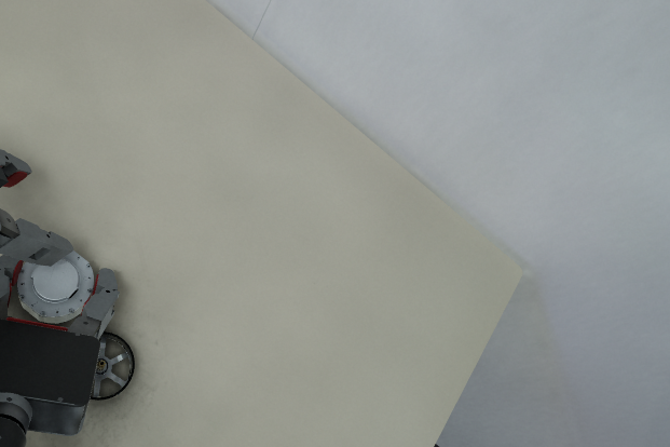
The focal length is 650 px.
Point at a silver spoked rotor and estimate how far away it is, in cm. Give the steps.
Location: (97, 385)
Opposite edges: (109, 399), (120, 337)
Size in the image = sqrt((120 - 109)^2 + (399 - 337)^2) = 63 px
Actual size ≈ 7.8 cm
Depth = focal length * actual size / size in the image = 650 * 7.8 / 63 = 80.5 cm
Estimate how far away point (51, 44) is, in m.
1.046
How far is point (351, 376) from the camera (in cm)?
95.0
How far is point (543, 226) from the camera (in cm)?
106.7
